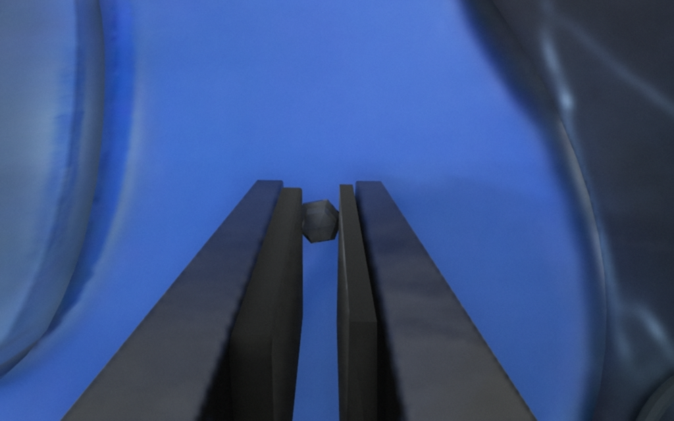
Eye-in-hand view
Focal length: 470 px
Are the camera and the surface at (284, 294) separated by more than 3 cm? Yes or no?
Yes.
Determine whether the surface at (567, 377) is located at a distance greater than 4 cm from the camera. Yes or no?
Yes.
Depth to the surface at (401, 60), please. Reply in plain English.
That's 10.5 cm.
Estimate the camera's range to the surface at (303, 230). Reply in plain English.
Somewhere near 7.1 cm.
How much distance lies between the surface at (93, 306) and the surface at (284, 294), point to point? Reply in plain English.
Roughly 7.1 cm in a straight line.
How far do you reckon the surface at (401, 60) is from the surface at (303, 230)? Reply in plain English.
Around 5.4 cm.
